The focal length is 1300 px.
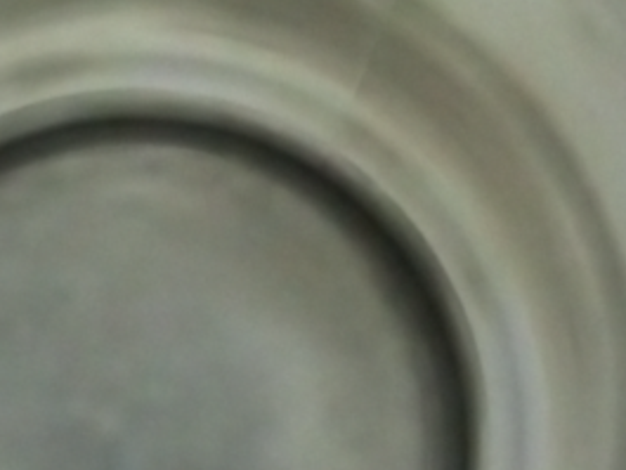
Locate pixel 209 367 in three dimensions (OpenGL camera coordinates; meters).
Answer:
(-0.010, -0.012, -0.123)

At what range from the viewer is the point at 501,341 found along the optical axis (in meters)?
0.12

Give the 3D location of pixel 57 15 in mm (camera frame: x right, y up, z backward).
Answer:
(-23, 20, -118)

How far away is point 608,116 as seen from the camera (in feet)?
0.32

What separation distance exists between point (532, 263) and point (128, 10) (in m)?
0.04

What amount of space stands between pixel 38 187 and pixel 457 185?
1.62 inches

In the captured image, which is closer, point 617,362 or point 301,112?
point 617,362

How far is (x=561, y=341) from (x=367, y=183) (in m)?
0.03

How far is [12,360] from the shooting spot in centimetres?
12.1

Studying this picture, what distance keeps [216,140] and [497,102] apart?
37mm

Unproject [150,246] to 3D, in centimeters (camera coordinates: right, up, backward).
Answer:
(-1.6, -0.1, -12.7)

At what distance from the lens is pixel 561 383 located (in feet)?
0.37

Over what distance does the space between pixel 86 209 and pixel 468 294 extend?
3.8cm

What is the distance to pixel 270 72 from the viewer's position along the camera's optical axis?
127 mm

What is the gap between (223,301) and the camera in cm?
12.6

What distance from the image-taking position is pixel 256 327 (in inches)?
4.94

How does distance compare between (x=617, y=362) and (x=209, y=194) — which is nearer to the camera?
(x=617, y=362)

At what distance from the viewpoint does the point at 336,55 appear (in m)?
0.12

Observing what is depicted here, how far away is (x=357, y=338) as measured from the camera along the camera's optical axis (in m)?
0.13
